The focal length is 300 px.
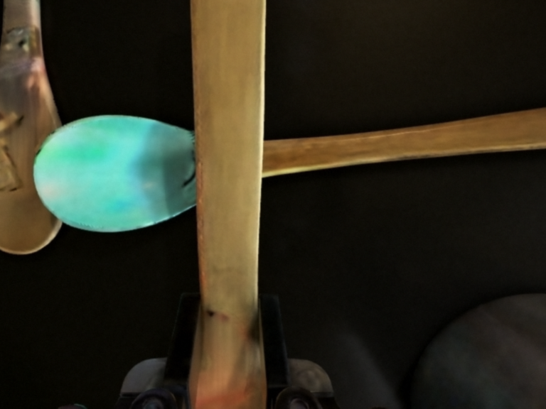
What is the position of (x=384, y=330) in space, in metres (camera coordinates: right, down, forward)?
(0.064, 0.074, 0.186)

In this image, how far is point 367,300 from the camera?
183 mm

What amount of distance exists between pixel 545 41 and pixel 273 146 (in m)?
0.145

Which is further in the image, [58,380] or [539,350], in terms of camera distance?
[58,380]

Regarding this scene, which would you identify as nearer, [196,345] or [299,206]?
[196,345]

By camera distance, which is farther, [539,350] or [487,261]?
[487,261]

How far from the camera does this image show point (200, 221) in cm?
10.4

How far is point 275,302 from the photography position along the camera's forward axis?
111 millimetres

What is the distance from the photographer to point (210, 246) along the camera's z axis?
0.347ft

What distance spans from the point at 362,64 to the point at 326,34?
2.5cm

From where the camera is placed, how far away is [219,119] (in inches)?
3.91

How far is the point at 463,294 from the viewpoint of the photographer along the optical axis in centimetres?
18.5

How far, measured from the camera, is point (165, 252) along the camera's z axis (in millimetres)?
174

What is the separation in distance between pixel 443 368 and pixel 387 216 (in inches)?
3.25

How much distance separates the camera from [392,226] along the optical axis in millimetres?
178

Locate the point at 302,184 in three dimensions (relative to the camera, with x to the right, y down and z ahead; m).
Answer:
(0.016, -0.011, 0.173)

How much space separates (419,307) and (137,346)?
171 millimetres

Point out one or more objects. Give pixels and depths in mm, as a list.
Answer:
- teal spoon (71, 167): 137 mm
